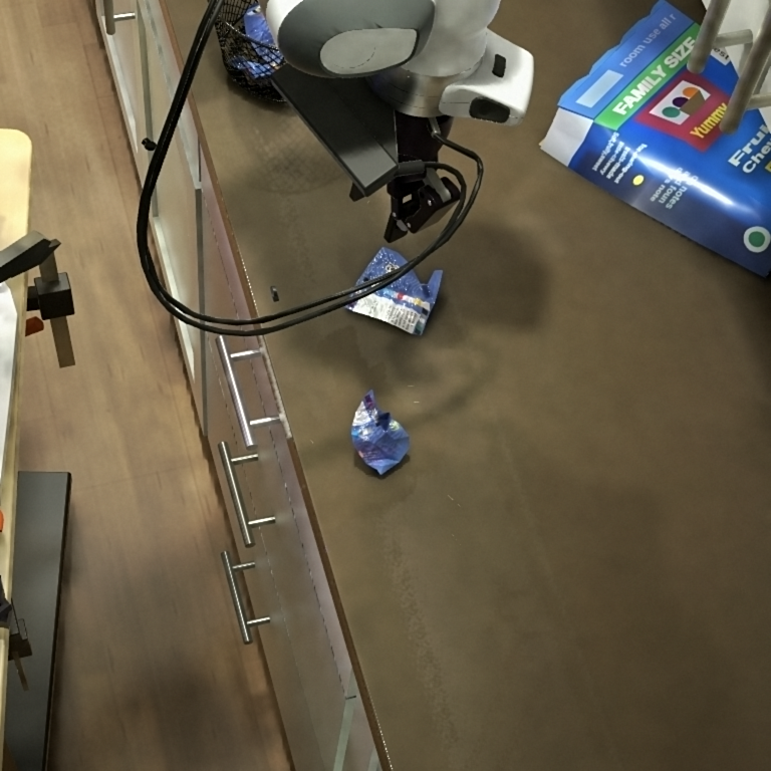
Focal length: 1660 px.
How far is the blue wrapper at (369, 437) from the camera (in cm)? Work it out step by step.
Actual size ≈ 4.0 cm
Edges: (356, 449), (392, 419)
Apparent size = √((392 − 356)² + (449 − 419)²) = 47 px
Depth = focal length × actual size ÷ apparent size = 1660 × 4.0 ÷ 47 = 141.3 cm
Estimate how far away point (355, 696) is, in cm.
155.9
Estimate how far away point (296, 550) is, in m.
1.677
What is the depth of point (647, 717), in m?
1.351
